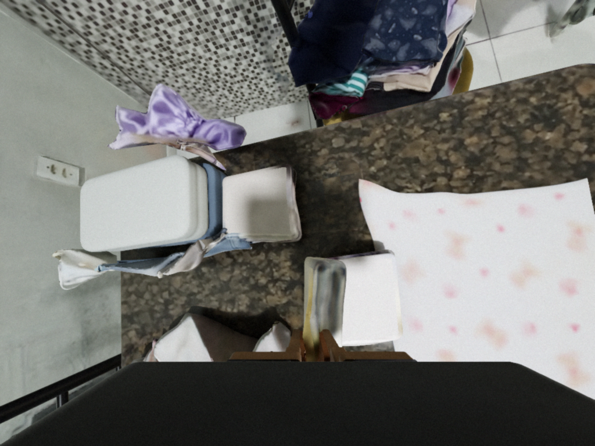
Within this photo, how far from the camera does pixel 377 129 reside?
317 mm

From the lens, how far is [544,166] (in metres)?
0.27

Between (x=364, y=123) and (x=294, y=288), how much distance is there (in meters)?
0.27

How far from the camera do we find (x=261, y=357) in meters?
0.08

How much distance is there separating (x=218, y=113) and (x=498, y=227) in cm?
138.1

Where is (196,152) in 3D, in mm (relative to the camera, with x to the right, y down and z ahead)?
(-115, -81, 245)

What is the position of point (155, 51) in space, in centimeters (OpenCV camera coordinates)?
(-56.7, -68.3, 85.3)

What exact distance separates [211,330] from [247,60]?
1048 mm

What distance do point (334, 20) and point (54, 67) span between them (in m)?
1.06

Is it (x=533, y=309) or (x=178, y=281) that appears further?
(x=178, y=281)

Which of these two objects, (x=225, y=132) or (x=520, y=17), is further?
(x=520, y=17)

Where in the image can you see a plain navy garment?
(330,54)

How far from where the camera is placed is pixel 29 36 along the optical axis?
732 mm

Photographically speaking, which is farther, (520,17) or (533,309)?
(520,17)

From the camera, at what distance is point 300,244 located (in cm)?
32.3

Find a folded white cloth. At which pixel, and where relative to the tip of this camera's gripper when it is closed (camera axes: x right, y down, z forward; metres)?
[332,285], offset (0.015, -0.033, 0.009)

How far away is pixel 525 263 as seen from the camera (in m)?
0.26

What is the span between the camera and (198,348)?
0.28 meters

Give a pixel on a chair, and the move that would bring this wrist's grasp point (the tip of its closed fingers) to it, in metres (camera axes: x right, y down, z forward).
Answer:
[285,18], offset (-0.032, -0.456, 0.258)

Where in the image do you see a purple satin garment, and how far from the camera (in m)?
[167,108], 0.244 m

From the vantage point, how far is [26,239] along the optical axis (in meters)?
0.66
